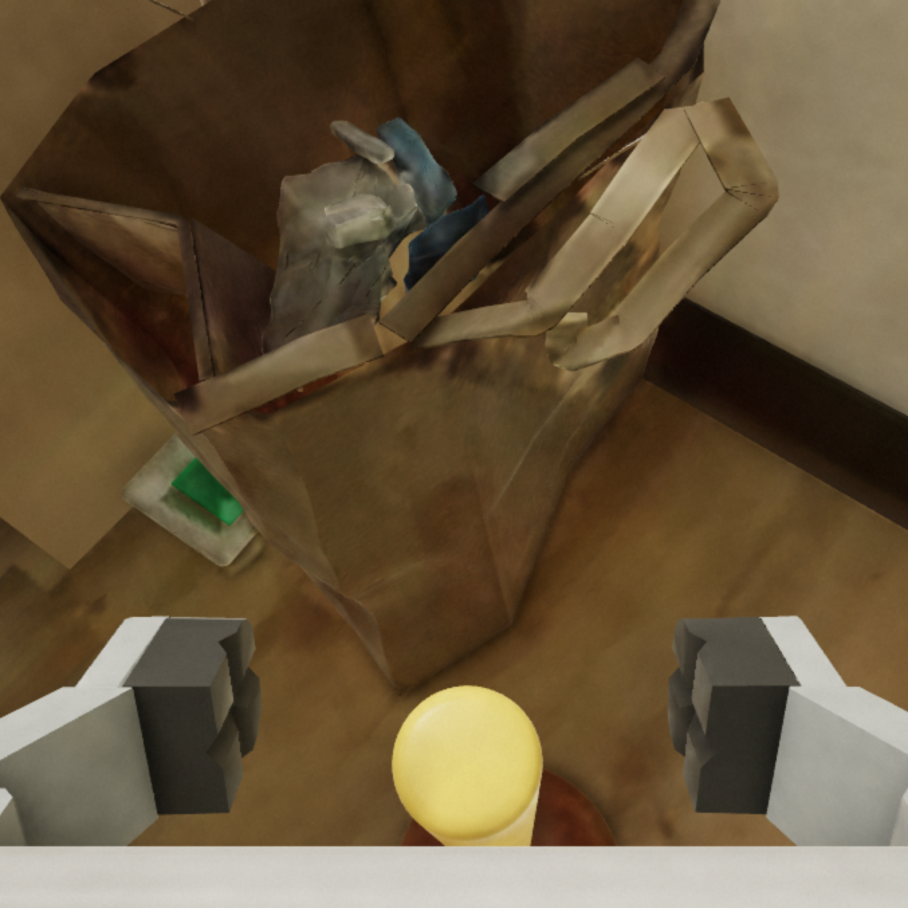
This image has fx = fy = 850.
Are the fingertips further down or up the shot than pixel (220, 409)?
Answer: Down.
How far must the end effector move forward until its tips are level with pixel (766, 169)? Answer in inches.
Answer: Around 7.7 inches.
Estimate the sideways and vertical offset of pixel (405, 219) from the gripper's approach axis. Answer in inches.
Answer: Left: 1.3 inches / up: 1.0 inches.
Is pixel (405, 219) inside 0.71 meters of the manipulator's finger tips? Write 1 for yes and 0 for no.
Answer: 1
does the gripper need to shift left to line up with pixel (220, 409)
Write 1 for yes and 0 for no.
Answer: 1
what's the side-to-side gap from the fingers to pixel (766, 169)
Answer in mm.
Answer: Right: 93 millimeters.
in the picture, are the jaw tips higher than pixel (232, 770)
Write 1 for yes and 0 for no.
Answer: 1.
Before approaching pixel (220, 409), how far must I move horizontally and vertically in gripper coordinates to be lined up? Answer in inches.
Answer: Left: 3.5 inches / down: 1.1 inches.
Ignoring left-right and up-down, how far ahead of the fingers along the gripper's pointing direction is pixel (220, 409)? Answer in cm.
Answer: Around 19.9 centimeters.
